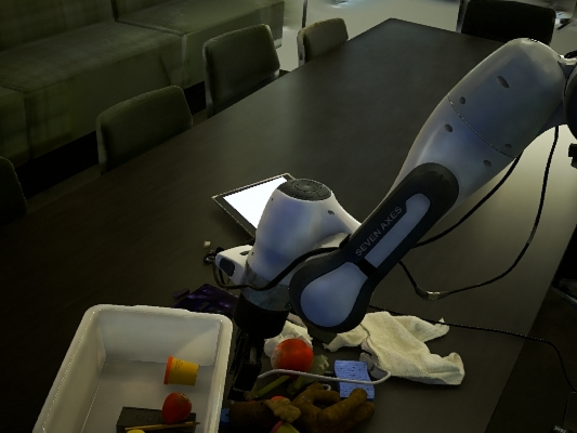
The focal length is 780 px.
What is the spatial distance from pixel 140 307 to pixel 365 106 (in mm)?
1602

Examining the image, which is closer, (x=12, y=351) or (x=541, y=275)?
(x=12, y=351)

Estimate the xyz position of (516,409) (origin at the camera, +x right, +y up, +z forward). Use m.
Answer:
(0.736, -0.623, 2.524)

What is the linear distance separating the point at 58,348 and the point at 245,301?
562 mm

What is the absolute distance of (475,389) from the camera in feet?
4.792

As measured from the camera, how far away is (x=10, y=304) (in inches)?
62.94

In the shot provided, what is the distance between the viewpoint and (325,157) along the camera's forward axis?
7.842 ft

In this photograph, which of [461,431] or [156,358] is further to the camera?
[156,358]

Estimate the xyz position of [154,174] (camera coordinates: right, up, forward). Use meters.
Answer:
(-0.377, 0.117, 2.197)

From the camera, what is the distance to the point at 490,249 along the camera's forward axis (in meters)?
1.944

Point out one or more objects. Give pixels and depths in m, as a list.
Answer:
- gray block (154, 418): 1.289 m
- brown plush toy (329, 421): 1.278 m
- white cloth (378, 331): 1.559 m
- red toy (175, 410): 1.265 m

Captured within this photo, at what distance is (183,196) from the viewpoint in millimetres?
2089

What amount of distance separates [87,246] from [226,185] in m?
0.479

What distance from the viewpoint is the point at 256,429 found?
1327mm

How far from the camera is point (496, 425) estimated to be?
8.034ft

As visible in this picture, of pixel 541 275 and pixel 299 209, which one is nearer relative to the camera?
pixel 299 209

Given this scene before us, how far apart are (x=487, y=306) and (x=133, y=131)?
1196 millimetres

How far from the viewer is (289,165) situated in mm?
2321
